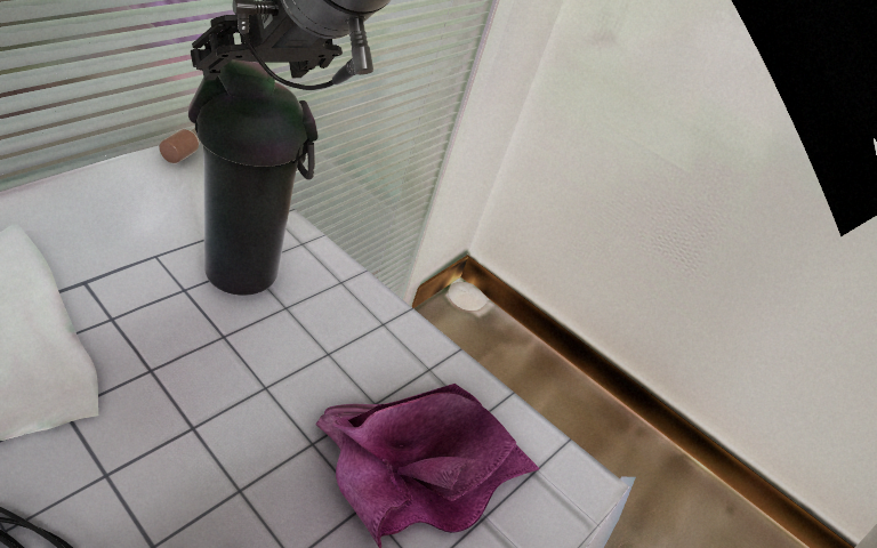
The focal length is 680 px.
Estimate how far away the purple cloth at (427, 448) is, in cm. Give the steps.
Actual size ≈ 11.2 cm
Endpoints: (417, 395), (444, 531)
Size in pixels = √((444 − 417)² + (531 − 395)²) = 139 px
Depth = focal length × actual size / size in pixels = 680 × 11.2 / 139 = 54.8 cm
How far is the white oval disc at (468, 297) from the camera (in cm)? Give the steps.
Actual size ≈ 10.4 cm
Endpoints: (452, 285), (480, 307)
Size in pixels = √((480 − 452)² + (307 − 285)²) = 36 px
Depth = focal length × actual size / size in pixels = 680 × 10.4 / 36 = 196.4 cm
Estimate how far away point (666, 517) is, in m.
1.512
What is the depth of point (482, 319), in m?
1.825
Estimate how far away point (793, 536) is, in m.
1.565
